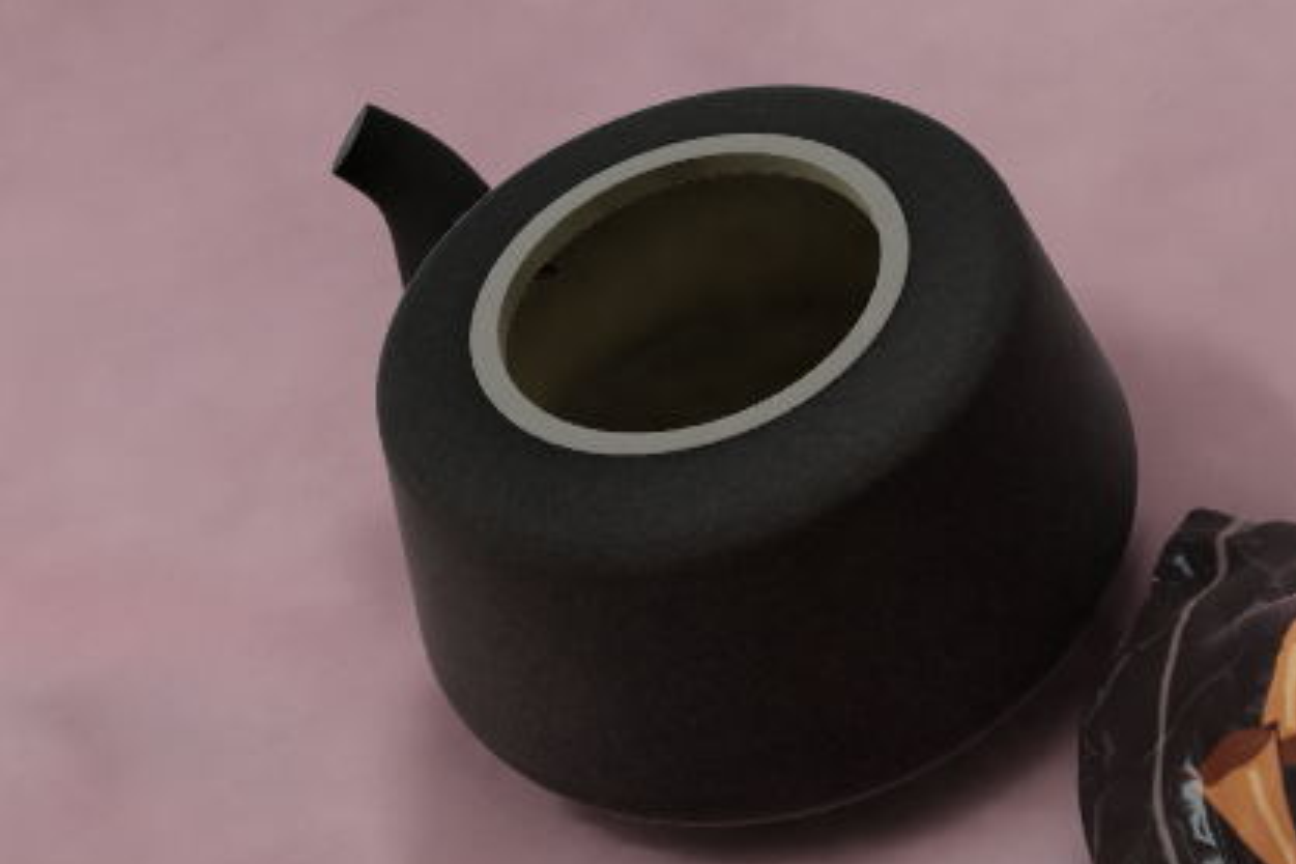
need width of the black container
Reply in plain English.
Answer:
Approximately 9 cm.
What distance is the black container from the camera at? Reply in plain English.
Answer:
59 cm, roughly.
